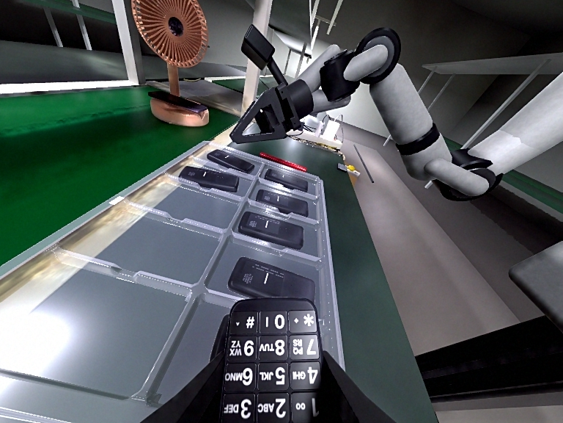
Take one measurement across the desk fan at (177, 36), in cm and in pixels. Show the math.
Physical span ≈ 16.4 cm
Edges: (152, 49), (205, 23)
Span in the image = √((205 - 152)² + (49 - 23)²) = 59 px
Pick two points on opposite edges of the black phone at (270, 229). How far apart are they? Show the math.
Physical span ≈ 10.8 cm
Edges: (240, 221), (304, 239)
Span in the image = √((304 - 240)² + (239 - 221)²) = 66 px
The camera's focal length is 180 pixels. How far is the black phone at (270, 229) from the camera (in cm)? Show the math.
Depth = focal length · physical span / span in the image = 180 · 10.8 / 66 = 29.5 cm
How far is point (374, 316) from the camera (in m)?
0.24
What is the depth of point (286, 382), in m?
0.08
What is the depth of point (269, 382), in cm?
7.8
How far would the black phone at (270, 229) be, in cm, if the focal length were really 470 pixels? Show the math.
Depth = focal length · physical span / span in the image = 470 · 10.8 / 66 = 76.9 cm
